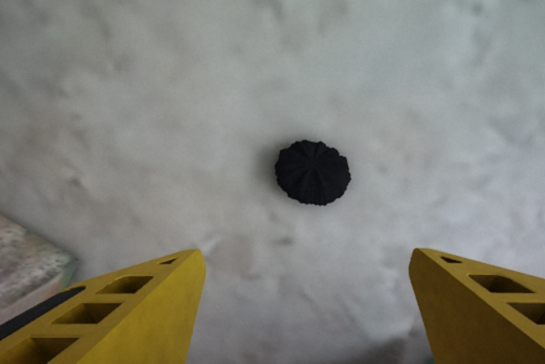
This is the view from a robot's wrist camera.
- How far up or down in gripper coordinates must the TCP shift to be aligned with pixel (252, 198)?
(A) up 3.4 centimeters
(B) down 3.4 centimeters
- B
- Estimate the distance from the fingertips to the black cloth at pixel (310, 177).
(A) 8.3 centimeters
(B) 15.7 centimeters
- A
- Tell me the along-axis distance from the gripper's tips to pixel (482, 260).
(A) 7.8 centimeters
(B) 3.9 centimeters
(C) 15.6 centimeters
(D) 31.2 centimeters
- A
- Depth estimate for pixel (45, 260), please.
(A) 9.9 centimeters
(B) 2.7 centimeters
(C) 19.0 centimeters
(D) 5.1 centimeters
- C
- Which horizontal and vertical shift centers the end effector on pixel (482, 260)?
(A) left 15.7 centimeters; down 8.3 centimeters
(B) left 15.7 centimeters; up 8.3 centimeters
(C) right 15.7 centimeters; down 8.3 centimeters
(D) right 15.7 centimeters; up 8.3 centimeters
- C
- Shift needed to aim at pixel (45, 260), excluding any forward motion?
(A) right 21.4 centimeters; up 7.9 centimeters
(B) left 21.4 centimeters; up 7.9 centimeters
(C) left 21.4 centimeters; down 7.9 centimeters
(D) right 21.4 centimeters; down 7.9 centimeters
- C
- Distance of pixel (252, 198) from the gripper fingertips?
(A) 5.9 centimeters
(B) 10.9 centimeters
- B
